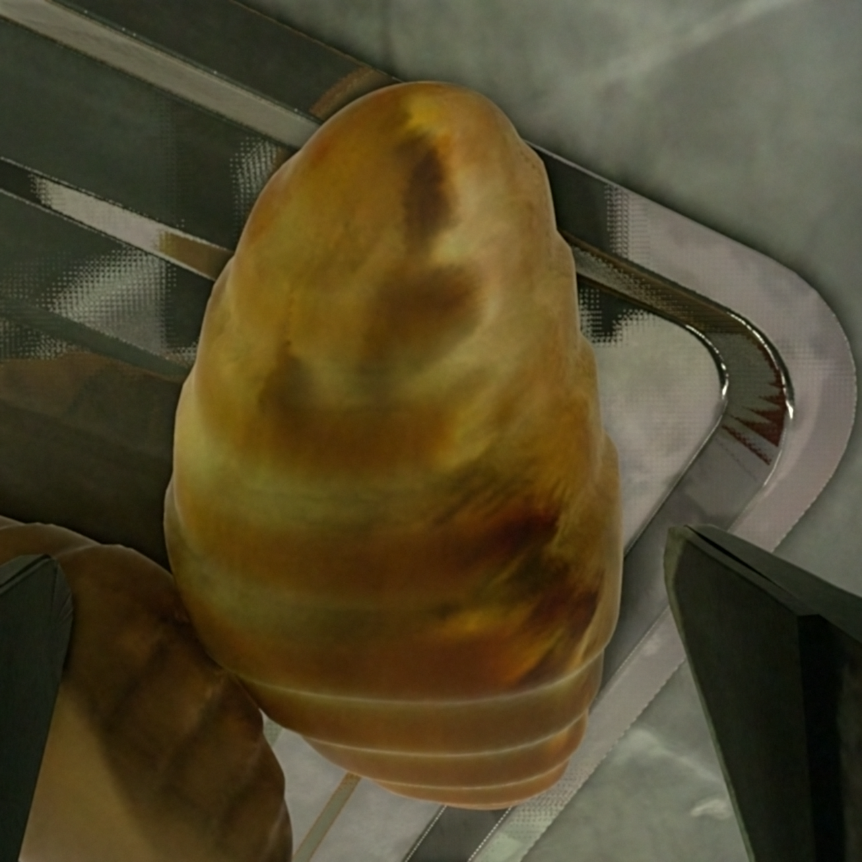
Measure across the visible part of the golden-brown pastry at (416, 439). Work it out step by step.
Real span ≈ 6.9 cm
Edges: (177, 408), (619, 467)
Span in the image = √((619 - 177)² + (467 - 408)²) = 446 px
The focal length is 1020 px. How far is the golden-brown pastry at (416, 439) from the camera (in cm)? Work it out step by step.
Distance = focal length · real span / span in the image = 1020 · 6.9 / 446 = 15.8 cm
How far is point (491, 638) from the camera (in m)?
0.149
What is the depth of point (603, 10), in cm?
15.3
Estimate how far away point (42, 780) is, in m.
0.160
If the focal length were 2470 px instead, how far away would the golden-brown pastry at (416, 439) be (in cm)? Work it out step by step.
Distance = focal length · real span / span in the image = 2470 · 6.9 / 446 = 38.2 cm
